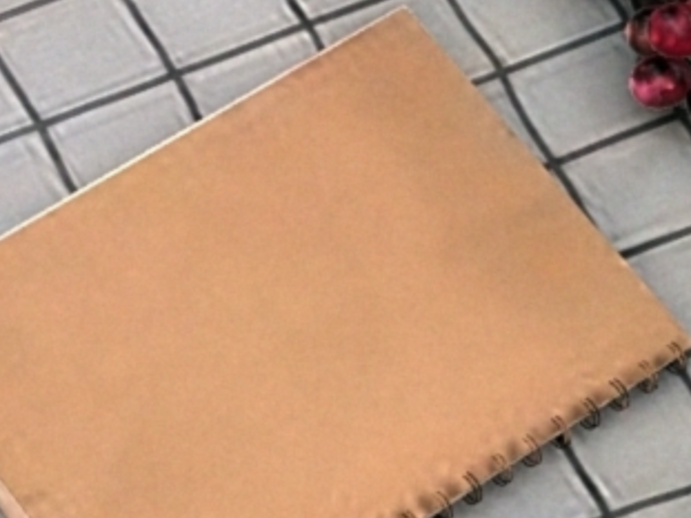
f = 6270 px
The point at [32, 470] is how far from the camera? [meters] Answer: 1.82 metres
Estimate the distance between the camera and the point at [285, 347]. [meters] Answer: 1.86 metres
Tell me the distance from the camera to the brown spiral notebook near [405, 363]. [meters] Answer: 1.87 metres
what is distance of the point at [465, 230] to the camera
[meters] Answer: 1.90 metres
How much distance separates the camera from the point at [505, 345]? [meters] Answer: 1.88 metres
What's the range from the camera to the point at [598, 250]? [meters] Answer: 1.90 metres
